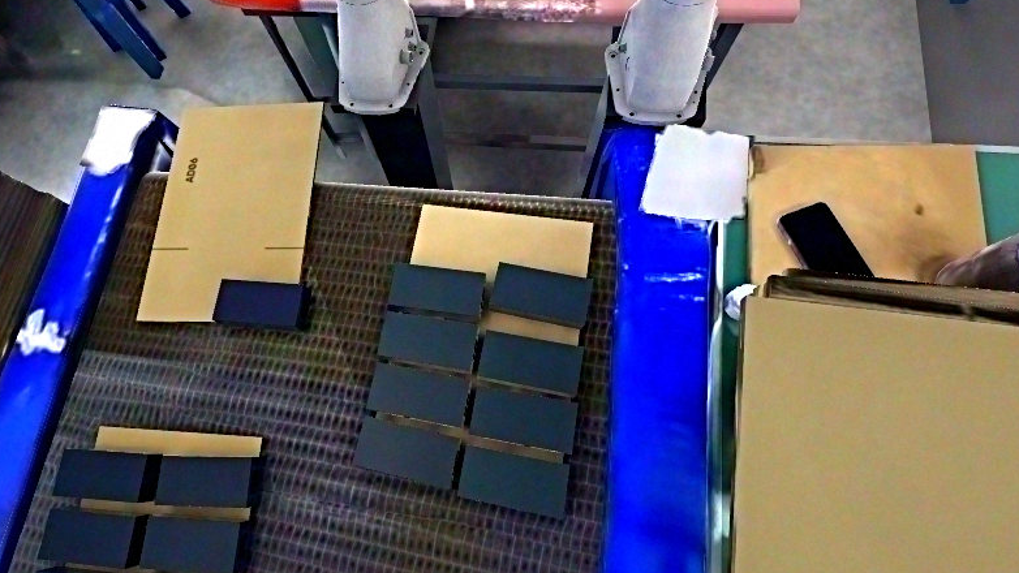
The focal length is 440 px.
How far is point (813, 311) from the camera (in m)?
0.434
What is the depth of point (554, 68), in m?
1.843
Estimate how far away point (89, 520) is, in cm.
70.6
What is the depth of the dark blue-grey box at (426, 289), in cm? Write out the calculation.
True span ≈ 15.7 cm
Edge pixels: (390, 285), (483, 297)
Apparent span = sqrt((483 - 390)^2 + (297 - 285)^2) = 94 px
Depth = focal length * true span / apparent span = 440 * 15.7 / 94 = 73.5 cm
